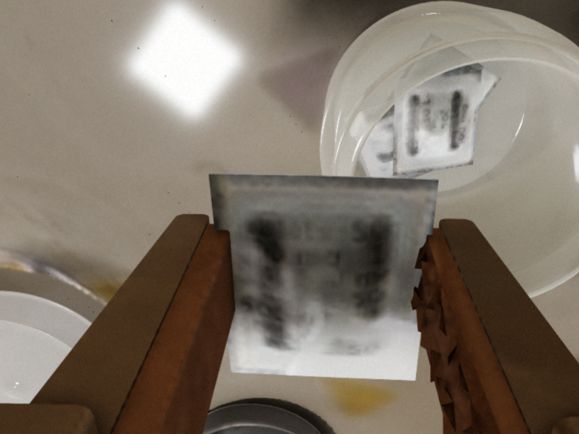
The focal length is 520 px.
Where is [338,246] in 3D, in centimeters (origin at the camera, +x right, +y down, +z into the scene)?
(0.6, 0.4, 6.2)

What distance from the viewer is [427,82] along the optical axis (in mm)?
151

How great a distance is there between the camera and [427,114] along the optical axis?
152 mm

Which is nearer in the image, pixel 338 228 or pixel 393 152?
pixel 338 228

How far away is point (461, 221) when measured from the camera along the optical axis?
6.4 centimetres

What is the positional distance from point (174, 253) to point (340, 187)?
0.067 ft

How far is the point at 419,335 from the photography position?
0.069 metres

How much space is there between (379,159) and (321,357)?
10.4cm

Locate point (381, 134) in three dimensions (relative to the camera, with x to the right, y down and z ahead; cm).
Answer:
(2.9, -2.6, 16.0)

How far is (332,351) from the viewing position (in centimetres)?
7.1

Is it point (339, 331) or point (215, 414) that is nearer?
point (339, 331)

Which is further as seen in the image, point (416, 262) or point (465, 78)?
point (465, 78)

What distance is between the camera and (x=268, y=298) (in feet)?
0.219

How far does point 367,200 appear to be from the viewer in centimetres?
6.1

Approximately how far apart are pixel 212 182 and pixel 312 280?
0.017 m

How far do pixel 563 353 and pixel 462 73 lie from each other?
12.4 cm

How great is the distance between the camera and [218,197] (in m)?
0.062
